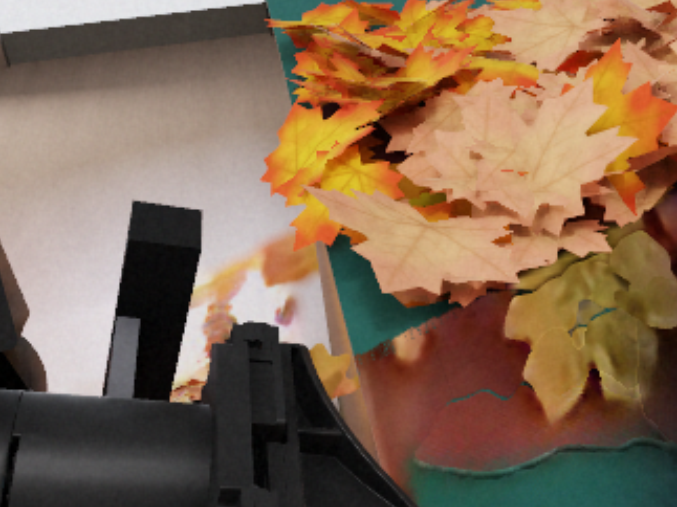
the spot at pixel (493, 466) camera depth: 430 millimetres
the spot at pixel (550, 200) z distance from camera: 558 millimetres
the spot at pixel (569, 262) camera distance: 559 millimetres
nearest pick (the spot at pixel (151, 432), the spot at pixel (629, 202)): the spot at pixel (151, 432)
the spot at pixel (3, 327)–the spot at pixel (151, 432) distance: 53 millimetres
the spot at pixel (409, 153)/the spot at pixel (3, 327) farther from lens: the spot at pixel (409, 153)
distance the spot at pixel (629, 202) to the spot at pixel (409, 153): 164 millimetres
